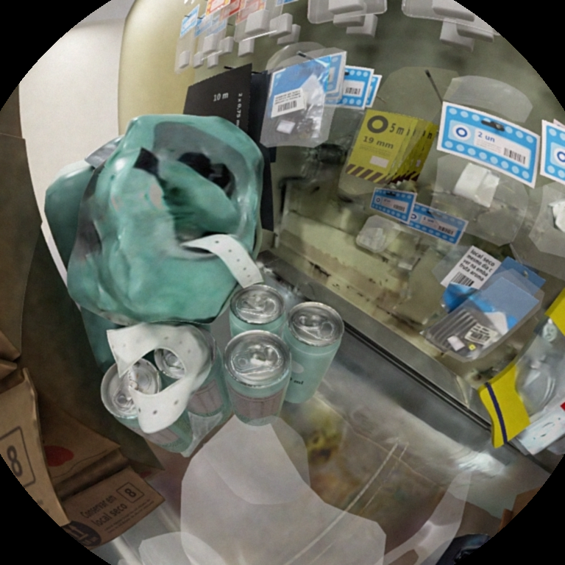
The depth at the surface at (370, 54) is 224 millimeters.
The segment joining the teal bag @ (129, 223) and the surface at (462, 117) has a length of 275 millimeters.
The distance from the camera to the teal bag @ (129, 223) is 114 millimeters.
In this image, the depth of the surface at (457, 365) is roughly 341 millimeters.
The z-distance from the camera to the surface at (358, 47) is 227 millimeters.
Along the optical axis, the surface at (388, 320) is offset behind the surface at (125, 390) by 306 millimeters.
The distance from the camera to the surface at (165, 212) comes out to 139 millimeters.
